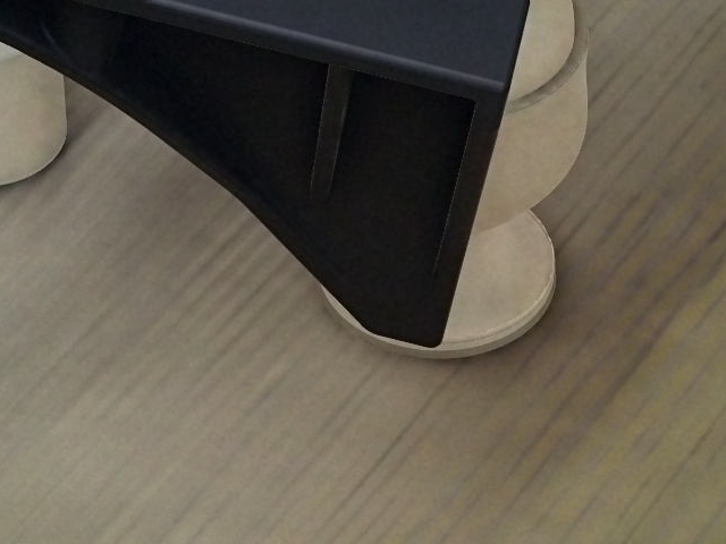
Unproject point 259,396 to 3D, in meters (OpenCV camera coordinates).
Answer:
(-0.018, 0.021, 0.543)

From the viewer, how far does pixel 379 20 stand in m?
0.452

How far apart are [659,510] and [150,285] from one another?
0.100 m

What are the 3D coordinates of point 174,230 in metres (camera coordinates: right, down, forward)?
(-0.034, -0.007, 0.572)

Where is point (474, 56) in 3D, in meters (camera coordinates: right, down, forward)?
(0.016, -0.030, 0.450)

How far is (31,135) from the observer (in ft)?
1.885

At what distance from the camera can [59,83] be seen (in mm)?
577

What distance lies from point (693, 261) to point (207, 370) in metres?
0.089

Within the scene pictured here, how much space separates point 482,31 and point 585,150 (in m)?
0.137

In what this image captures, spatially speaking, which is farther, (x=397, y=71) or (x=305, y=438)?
(x=305, y=438)

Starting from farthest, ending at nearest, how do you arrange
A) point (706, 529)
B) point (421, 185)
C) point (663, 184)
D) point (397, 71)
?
point (663, 184) > point (706, 529) > point (421, 185) > point (397, 71)

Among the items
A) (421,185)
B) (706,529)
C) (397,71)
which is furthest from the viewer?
(706,529)

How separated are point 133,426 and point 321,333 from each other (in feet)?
0.126

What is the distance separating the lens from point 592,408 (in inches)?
21.32

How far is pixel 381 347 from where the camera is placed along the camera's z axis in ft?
1.806

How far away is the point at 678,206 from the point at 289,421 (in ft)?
0.286

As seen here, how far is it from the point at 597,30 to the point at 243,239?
0.289ft

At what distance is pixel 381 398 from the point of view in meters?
0.543

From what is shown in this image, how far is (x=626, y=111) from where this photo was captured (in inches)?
23.47

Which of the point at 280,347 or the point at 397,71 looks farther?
the point at 280,347

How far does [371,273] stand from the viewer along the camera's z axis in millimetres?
505

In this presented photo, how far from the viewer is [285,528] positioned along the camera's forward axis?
522 mm

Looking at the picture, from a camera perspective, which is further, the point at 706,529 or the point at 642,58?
the point at 642,58
